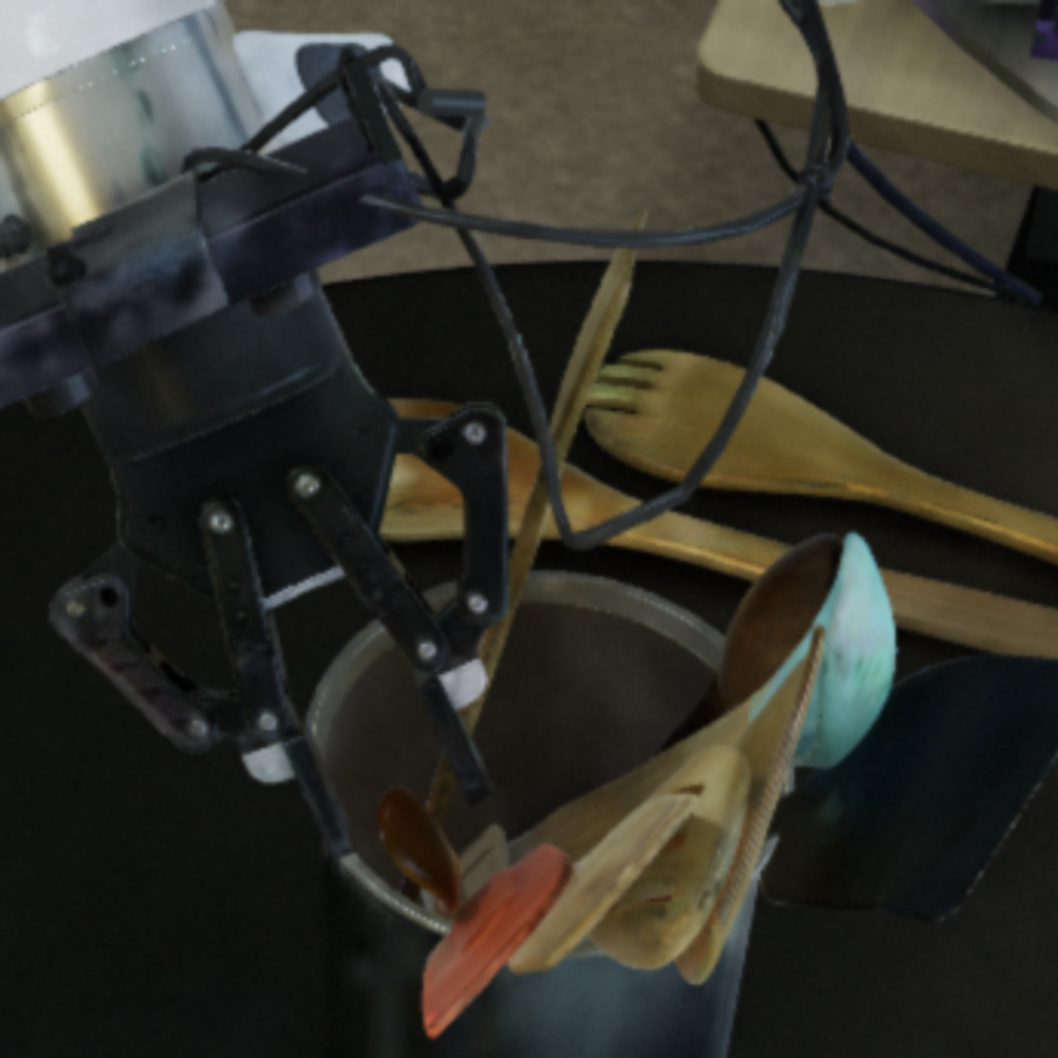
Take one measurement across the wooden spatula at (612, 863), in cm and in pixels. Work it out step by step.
Actual size: about 6.2 cm
Edge pixels: (517, 975), (671, 794)
Size in pixels = sqrt((671 - 517)^2 + (975 - 794)^2) = 238 px
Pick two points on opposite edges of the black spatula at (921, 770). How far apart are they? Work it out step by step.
Actual size: about 8.6 cm
Edge pixels: (831, 910), (999, 653)
Size in pixels = sqrt((999 - 831)^2 + (910 - 653)^2) = 307 px
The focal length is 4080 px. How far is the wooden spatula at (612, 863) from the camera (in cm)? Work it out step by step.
Distance = focal length * actual size / size in pixels = 4080 * 6.2 / 238 = 106.3 cm
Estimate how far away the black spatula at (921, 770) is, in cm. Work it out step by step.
Distance = focal length * actual size / size in pixels = 4080 * 8.6 / 307 = 114.3 cm
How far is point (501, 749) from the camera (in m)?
1.314
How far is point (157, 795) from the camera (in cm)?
140.4
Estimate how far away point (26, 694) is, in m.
1.434
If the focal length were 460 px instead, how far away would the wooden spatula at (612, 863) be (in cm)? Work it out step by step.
Distance = focal length * actual size / size in pixels = 460 * 6.2 / 238 = 12.0 cm
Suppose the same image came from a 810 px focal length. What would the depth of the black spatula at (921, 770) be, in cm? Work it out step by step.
Distance = focal length * actual size / size in pixels = 810 * 8.6 / 307 = 22.7 cm
